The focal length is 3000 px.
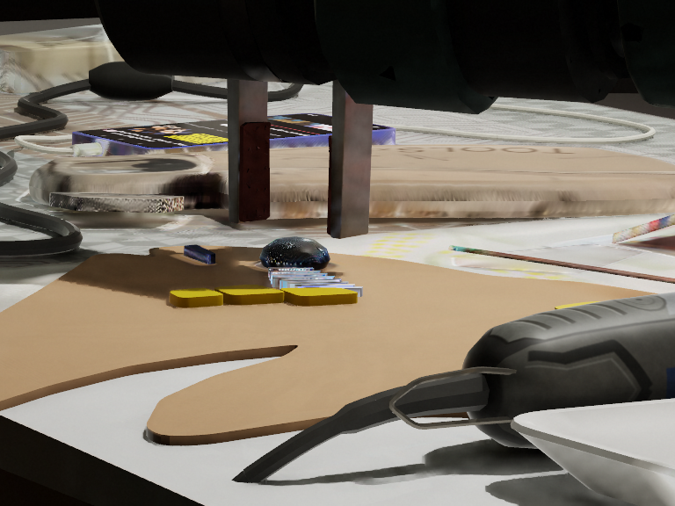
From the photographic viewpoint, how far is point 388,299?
3.780ft

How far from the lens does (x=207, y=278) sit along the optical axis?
118.8cm

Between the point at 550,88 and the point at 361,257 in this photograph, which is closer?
the point at 550,88

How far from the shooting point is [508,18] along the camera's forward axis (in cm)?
54.4

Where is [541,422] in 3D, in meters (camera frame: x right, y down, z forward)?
(0.060, 0.050, 0.883)

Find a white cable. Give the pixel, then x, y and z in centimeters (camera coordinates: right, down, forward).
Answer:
(527,140), at (10.4, -6.2, 164.4)

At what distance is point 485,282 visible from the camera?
1.192 metres

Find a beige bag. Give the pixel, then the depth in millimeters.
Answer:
(518, 193), 1369 millimeters

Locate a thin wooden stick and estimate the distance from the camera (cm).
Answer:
(624,273), 123.3 cm

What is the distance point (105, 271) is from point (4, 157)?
12.36 inches

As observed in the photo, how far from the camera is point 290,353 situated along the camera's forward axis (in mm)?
1046

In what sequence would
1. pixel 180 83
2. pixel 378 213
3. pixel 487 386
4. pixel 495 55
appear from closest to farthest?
pixel 495 55 < pixel 487 386 < pixel 378 213 < pixel 180 83

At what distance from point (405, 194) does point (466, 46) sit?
801 millimetres

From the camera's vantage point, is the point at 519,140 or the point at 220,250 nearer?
the point at 220,250

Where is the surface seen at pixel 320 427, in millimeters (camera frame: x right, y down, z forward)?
(-5, 51, 879)

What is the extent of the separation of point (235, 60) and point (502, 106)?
121.6cm

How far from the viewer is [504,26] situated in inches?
21.47

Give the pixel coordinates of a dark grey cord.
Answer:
(125,79)

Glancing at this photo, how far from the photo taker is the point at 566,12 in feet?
1.785

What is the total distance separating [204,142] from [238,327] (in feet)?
1.476

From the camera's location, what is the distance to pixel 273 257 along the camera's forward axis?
1.208 meters
